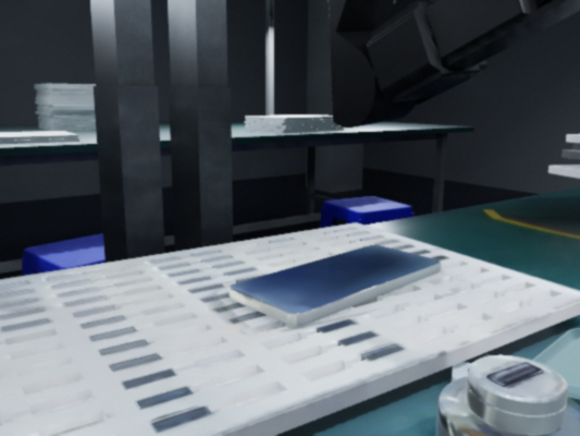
For the log: distance between the silver cylinder at (525, 372) and the spot at pixel (61, 383)? Answer in cm.
=> 21.1 cm
What depth does the camera see the silver cylinder at (525, 372) at? Answer in cm.
=> 22.3 cm
Compare the dark blue phone at (312, 295) with the spot at pixel (134, 100): which one is closer to the camera?
=> The dark blue phone at (312, 295)
How far into the scene is the spot at pixel (61, 383), counting from the camera? Answer in cm.
=> 26.3 cm
